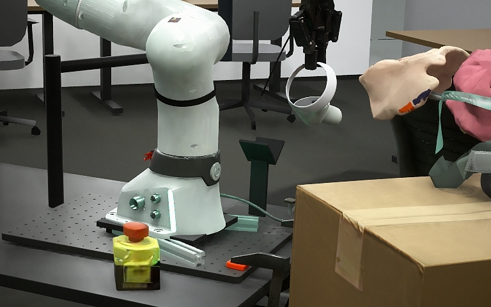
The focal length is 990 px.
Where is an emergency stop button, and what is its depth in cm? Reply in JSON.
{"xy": [135, 256], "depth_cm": 158.0}
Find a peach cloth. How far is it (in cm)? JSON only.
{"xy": [392, 98], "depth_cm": 183.8}
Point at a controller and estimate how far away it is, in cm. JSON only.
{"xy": [321, 105], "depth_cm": 174.7}
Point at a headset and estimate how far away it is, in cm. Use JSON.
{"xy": [445, 175], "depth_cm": 146.6}
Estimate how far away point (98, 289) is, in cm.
159.8
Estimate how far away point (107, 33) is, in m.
1.715
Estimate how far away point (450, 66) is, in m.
1.888
